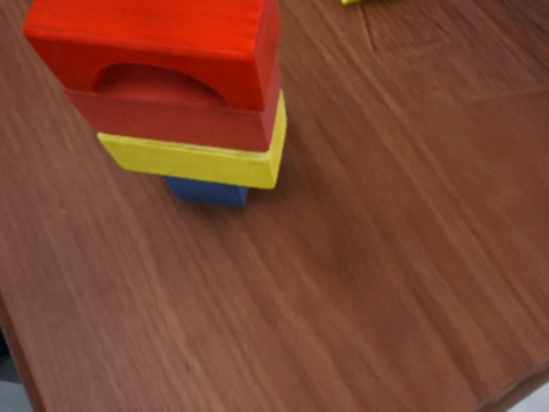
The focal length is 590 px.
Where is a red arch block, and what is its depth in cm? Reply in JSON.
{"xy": [211, 39], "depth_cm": 14.4}
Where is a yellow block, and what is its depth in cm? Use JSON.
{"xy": [152, 159], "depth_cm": 21.2}
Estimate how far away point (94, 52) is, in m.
0.151
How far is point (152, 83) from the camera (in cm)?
17.4
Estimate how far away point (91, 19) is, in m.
0.147
